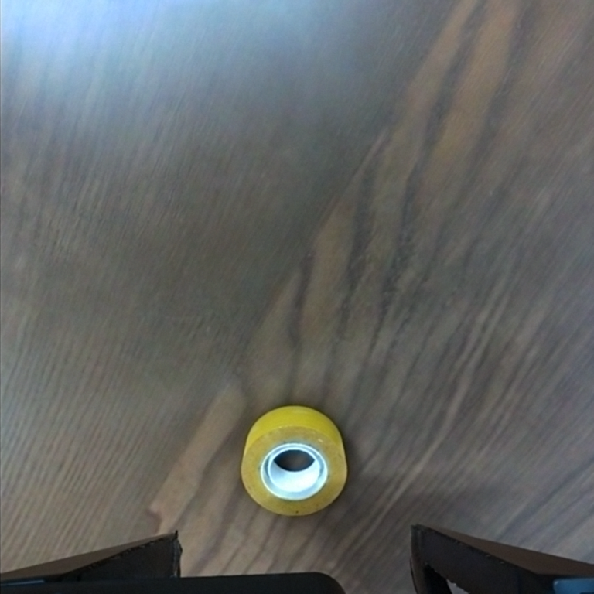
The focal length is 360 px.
please estimate depth for the spot at (39, 242)

0.181 metres

Could you tell me how far apart the spot at (14, 109) and the spot at (468, 179) really are?

0.213 metres

Judge whether the spot at (14, 109) lies more than 0.37 metres away from the camera. Return a boolean.

False

Give an estimate of the distance between the spot at (89, 183) and the spot at (43, 110).

0.036 metres

How far off is the spot at (225, 106) from whoever took this picture?

0.166 metres

how far between the spot at (186, 22) and the spot at (39, 242)

0.124 metres

How far does the camera sit from the spot at (43, 110)?

0.167 metres

